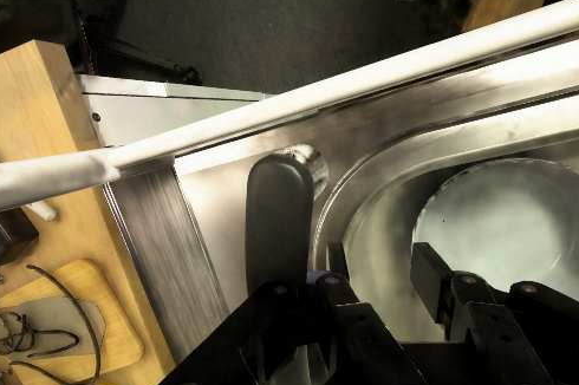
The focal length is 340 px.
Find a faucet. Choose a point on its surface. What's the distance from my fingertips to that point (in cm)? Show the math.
Where the fingertips would meet: at (376, 260), depth ≈ 17.1 cm
Faucet: at (272, 236), depth ≈ 11.7 cm
Forward = object depth - fingertip depth = 11.7 - 17.1 = -5.4 cm
Right of the fingertips ≈ -4.5 cm
Down from the fingertips ≈ -1.5 cm
Straight-line distance = sqrt(forward^2 + right^2 + down^2) = sqrt((-5.4)^2 + (-4.5)^2 + (-1.5)^2) = 7.2 cm
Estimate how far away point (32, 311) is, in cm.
35.2
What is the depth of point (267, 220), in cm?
11.5
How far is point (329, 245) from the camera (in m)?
0.16
